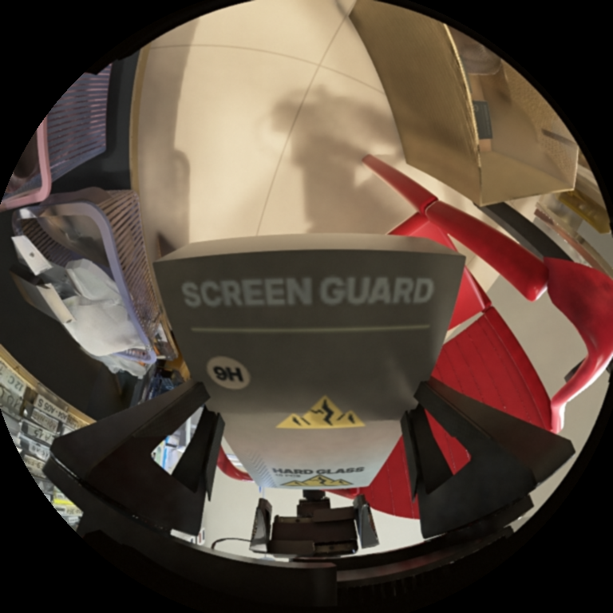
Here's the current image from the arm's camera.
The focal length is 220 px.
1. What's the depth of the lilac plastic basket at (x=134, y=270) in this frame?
0.302 meters.
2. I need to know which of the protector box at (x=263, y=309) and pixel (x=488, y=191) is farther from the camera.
Pixel (x=488, y=191).
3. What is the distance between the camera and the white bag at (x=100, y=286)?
0.233 meters.
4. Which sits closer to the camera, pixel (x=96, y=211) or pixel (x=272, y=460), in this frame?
Pixel (x=272, y=460).
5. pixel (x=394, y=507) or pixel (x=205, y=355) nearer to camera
Pixel (x=205, y=355).
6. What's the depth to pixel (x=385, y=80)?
0.231 meters.
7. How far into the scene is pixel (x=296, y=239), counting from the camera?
0.066 meters.
